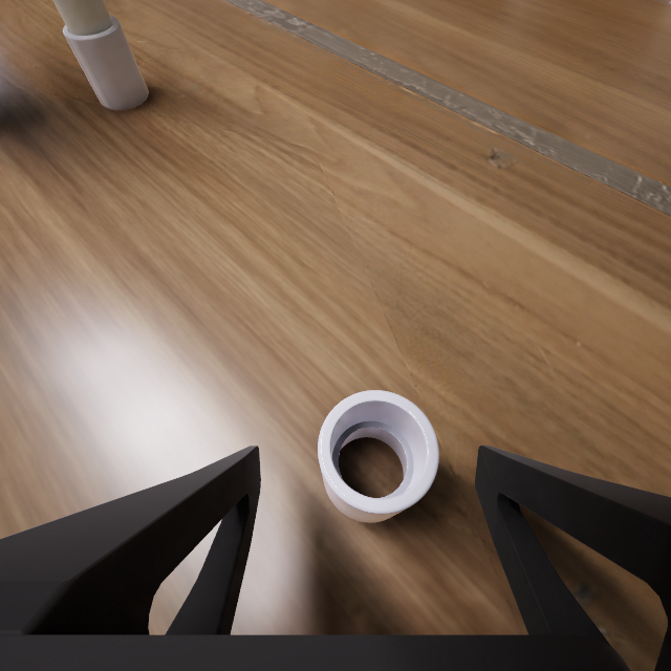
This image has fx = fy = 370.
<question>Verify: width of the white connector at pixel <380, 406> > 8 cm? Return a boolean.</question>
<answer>false</answer>
